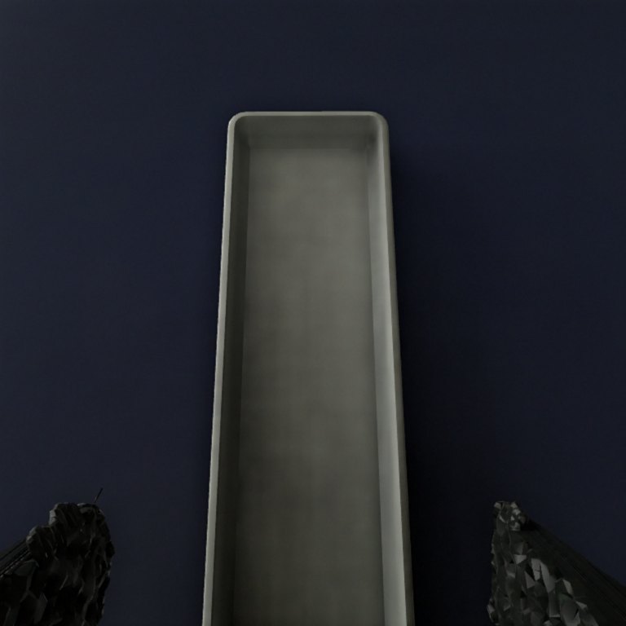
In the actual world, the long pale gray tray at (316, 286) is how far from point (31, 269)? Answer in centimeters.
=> 7.9 cm
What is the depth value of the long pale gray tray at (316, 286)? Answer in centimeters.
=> 15.1 cm
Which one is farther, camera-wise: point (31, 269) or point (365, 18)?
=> point (365, 18)
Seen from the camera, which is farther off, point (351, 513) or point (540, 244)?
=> point (540, 244)
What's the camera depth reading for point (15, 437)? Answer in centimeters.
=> 14.1 cm
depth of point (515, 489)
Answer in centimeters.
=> 13.7 cm
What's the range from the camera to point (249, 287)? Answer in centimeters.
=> 15.1 cm
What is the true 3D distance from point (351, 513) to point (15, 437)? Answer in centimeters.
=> 8.6 cm
